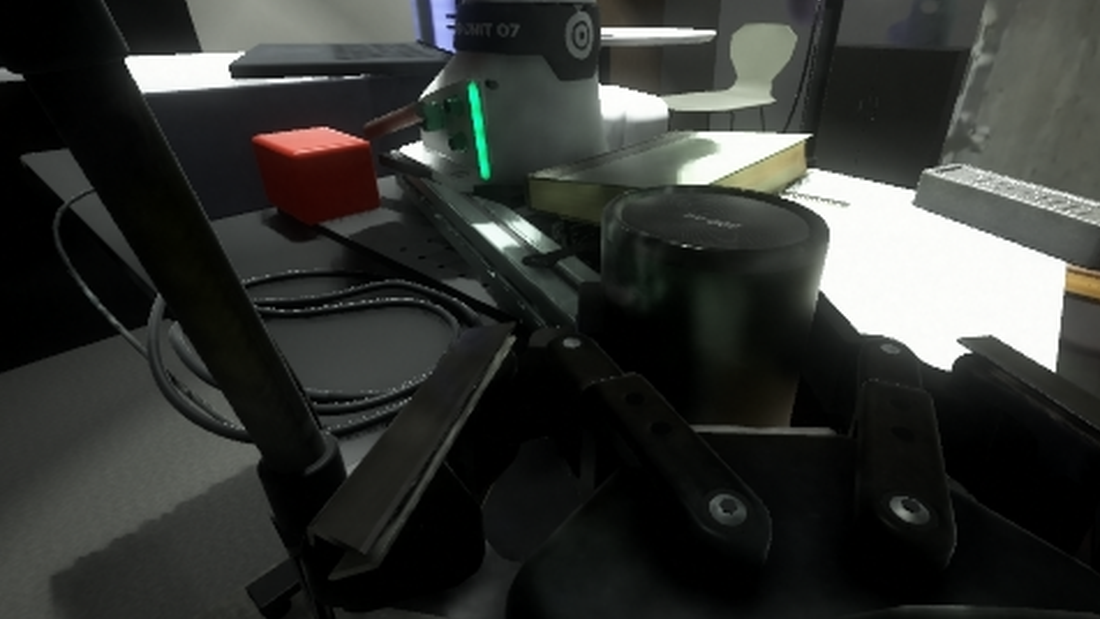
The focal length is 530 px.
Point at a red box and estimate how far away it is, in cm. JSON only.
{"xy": [303, 190], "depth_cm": 46.5}
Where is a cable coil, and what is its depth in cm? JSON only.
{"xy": [361, 403], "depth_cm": 26.7}
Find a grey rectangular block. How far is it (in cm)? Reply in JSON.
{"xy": [1041, 209], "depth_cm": 34.1}
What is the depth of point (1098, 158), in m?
1.109
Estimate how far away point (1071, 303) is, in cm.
122.7
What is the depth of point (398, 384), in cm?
29.9
